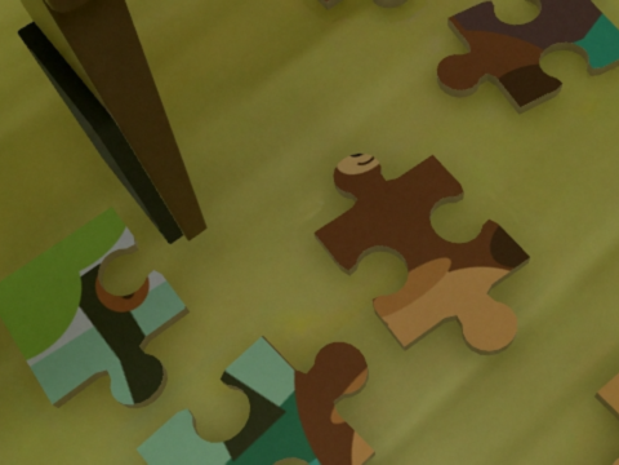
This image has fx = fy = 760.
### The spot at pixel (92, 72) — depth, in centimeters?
about 9.7 centimetres

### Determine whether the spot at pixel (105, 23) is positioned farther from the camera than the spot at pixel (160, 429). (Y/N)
N

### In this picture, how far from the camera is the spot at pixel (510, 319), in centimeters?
about 13.3 centimetres

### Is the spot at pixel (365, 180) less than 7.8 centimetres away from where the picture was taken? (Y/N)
N

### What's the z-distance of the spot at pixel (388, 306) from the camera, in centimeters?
about 13.8 centimetres

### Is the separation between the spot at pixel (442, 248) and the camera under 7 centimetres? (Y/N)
N

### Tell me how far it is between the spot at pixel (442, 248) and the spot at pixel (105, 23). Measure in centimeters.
about 7.5 centimetres

